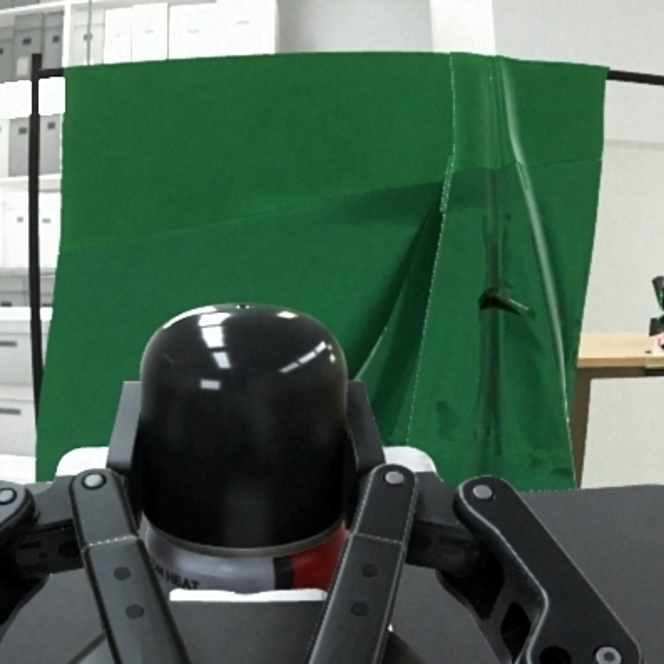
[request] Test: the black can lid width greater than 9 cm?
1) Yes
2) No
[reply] 2
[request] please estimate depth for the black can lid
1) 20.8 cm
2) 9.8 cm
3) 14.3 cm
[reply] 3
